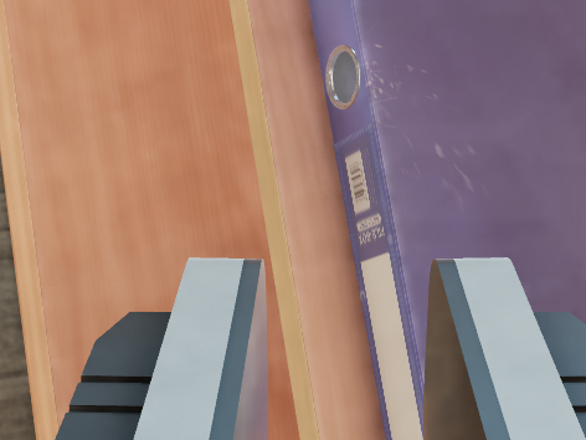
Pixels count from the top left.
As for the spot at (163, 223) and the spot at (507, 160), the farther away is the spot at (163, 223).
As for the spot at (88, 11) and the spot at (484, 358), the farther away is the spot at (88, 11).
From the viewpoint of this photo, the spot at (41, 375) is 848 millimeters away.
From the viewpoint of this photo, the spot at (220, 251) is 905 millimeters away.
